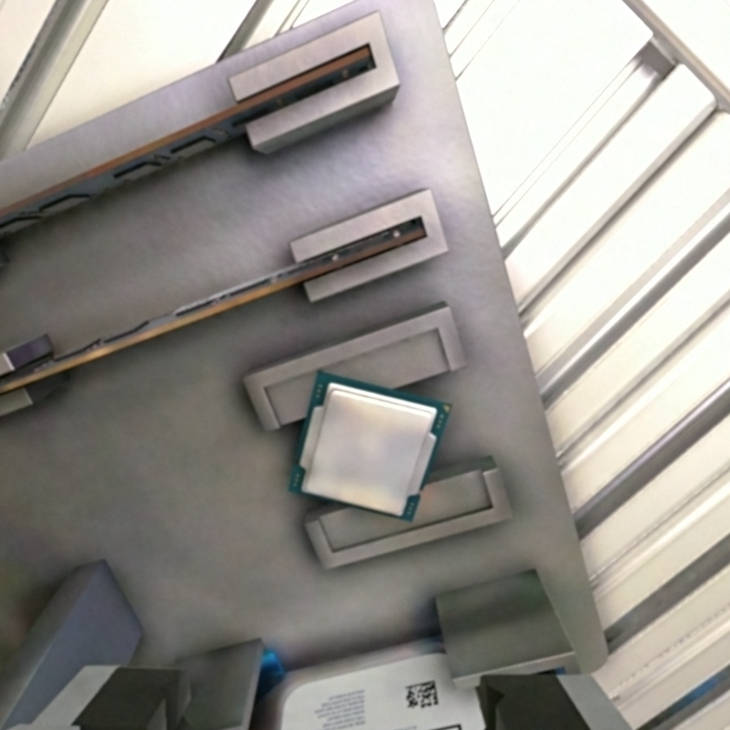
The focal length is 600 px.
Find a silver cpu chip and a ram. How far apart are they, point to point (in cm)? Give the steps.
Silver cpu chip: pixel (348, 436), depth ≈ 16.3 cm
Ram: pixel (246, 293), depth ≈ 13.5 cm
Gap in the image plane ≈ 4.2 cm
Depth gap = 16.3 - 13.5 = 2.8 cm
Total distance = sqrt(gap in the image plane^2 + depth gap^2) = sqrt(4.2^2 + 2.8^2) = 5.0 cm
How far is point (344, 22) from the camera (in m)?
0.140
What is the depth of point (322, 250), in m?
0.136
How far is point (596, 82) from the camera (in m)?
0.147
